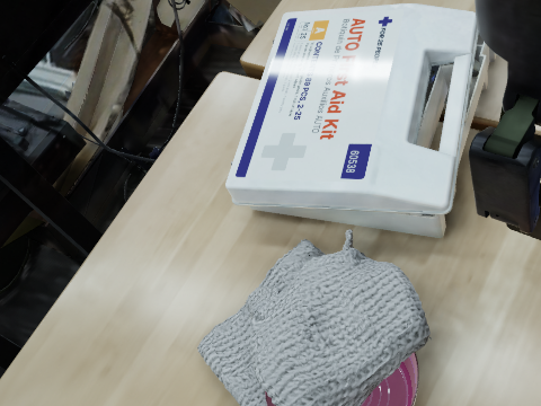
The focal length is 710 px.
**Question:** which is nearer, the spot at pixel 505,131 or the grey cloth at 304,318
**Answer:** The spot at pixel 505,131.

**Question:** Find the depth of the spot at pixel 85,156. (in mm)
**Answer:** 2132 mm.

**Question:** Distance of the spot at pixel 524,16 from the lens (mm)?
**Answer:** 265 mm.

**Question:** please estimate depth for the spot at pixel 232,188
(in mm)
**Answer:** 646 mm.

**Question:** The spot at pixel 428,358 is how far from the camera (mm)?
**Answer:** 565 mm.

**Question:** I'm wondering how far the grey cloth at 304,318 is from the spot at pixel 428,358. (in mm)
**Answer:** 112 mm.

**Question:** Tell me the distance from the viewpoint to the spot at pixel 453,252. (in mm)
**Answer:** 609 mm.

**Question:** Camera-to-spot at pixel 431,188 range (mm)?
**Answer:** 588 mm.

